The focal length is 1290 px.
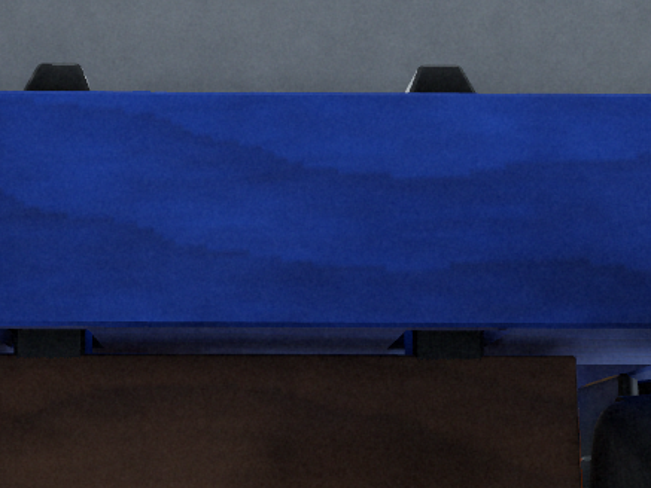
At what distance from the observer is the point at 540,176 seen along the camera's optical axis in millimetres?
87

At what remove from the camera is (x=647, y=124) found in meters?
0.088

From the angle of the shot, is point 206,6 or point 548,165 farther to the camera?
point 206,6

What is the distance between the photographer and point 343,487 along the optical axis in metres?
0.090

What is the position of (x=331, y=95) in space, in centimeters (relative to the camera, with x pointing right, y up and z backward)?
(0.0, 1.0, -8.7)

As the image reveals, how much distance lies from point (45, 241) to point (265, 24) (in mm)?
98

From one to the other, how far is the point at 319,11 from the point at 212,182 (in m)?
0.097

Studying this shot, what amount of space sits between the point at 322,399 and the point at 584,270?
0.065 feet

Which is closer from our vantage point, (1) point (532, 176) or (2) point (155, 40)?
(1) point (532, 176)

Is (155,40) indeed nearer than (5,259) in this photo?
No

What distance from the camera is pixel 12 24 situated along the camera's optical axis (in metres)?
0.174

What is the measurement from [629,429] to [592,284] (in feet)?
0.033

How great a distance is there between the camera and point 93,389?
0.293ft

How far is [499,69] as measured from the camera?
0.582 ft

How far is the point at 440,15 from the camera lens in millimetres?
178

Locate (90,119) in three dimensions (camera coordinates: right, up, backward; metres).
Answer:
(-0.016, 0.008, -0.085)

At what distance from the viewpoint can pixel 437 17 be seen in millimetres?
178

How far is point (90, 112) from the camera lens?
8.6 centimetres

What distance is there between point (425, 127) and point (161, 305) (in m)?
0.021

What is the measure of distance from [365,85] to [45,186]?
96 mm

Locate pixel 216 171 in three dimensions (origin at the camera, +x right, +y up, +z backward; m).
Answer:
(-0.007, 0.005, -0.085)
